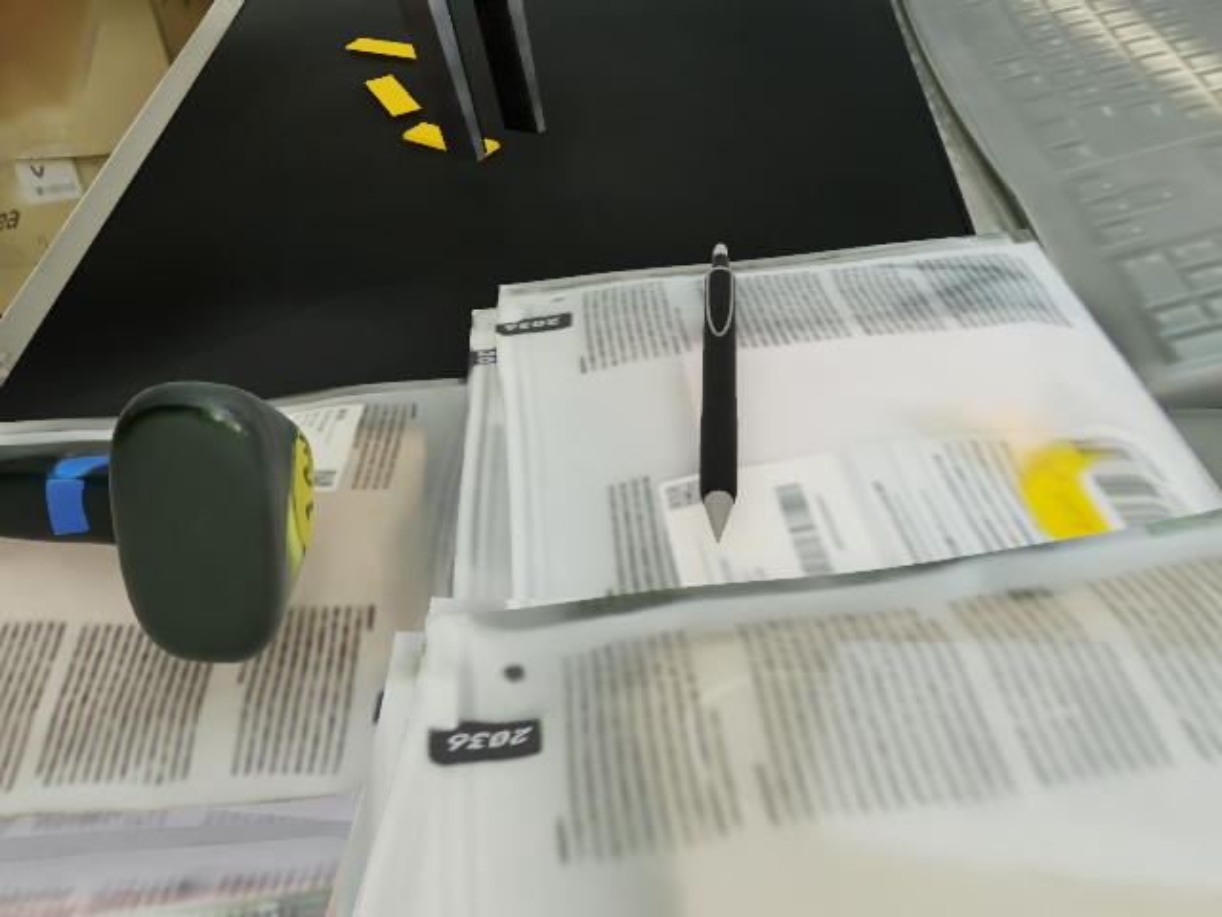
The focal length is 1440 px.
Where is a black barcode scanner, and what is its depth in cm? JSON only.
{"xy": [189, 486], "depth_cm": 31.8}
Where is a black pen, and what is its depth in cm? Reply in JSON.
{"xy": [715, 377], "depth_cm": 37.3}
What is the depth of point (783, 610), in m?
0.287
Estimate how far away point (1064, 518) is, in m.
0.330
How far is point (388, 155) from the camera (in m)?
0.702
